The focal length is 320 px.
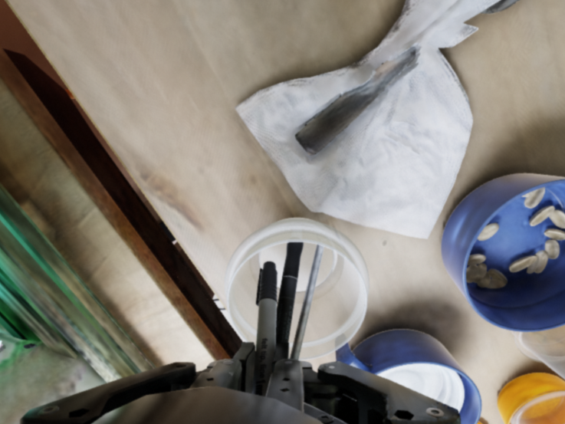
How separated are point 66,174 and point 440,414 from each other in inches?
12.96

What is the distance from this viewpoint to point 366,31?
0.215m

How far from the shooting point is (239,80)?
0.225 meters

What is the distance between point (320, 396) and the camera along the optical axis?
0.416 ft

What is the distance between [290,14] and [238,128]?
3.03 inches

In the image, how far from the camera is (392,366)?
0.743 ft

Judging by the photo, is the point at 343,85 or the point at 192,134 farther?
the point at 192,134

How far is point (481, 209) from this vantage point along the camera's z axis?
0.206 m

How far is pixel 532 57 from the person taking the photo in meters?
0.215

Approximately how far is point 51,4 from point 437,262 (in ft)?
1.051

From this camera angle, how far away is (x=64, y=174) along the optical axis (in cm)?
29.7

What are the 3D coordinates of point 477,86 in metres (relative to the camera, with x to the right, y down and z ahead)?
(0.130, -0.083, 0.221)

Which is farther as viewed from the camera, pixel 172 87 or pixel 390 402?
pixel 172 87

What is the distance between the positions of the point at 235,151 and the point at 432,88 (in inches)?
5.42

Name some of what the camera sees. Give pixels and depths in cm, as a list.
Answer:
- utensil (356, 99): 21.4 cm
- white napkin (428, 140): 22.6 cm
- orange bowl (512, 402): 26.7 cm

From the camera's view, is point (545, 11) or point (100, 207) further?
point (100, 207)

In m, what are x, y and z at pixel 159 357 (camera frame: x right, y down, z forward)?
(-0.136, 0.162, 0.349)

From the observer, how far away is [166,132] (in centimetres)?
23.6
